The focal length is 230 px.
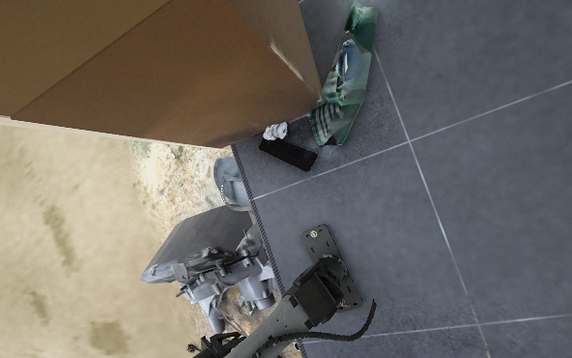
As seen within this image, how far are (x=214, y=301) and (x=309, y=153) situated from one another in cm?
64.3

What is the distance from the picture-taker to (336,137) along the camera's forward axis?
1.639 feet

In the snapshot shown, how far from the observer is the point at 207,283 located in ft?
2.03

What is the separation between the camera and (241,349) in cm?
36.2

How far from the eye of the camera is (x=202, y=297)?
61.6 cm

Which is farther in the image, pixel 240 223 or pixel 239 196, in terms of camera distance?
pixel 239 196

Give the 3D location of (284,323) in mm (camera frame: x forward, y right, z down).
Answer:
(386, -2, 242)

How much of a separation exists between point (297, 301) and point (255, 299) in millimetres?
331

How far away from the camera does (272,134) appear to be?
0.56m

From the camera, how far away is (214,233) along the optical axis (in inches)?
25.93

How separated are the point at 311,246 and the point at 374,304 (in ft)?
0.57

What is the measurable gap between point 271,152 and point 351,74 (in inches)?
9.64

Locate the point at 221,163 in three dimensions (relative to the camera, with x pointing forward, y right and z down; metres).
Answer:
(0.830, -0.225, -0.056)

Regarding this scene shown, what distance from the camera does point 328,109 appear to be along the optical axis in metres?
0.51

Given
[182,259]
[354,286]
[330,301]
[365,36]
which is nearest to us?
[330,301]

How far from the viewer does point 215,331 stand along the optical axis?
2.709 ft

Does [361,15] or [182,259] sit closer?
[361,15]
